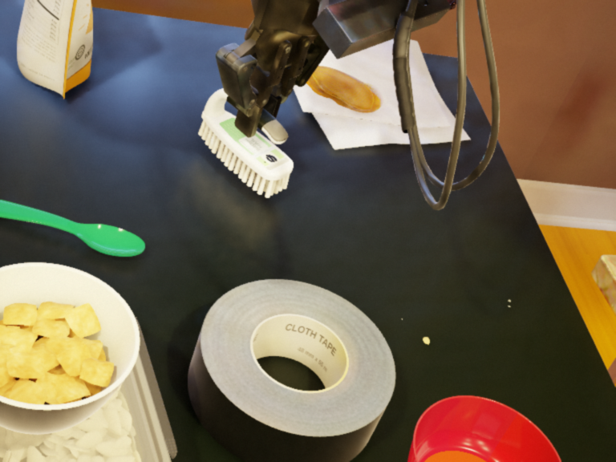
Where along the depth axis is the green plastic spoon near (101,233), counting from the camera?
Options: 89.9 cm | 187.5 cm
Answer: 89.9 cm
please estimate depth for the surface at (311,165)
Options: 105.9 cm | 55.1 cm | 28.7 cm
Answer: 105.9 cm
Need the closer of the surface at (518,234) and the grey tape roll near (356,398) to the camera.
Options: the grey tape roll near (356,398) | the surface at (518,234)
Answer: the grey tape roll near (356,398)
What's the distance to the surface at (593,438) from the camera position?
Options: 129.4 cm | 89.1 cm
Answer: 89.1 cm
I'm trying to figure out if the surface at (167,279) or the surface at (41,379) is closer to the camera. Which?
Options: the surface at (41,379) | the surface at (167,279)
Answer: the surface at (41,379)
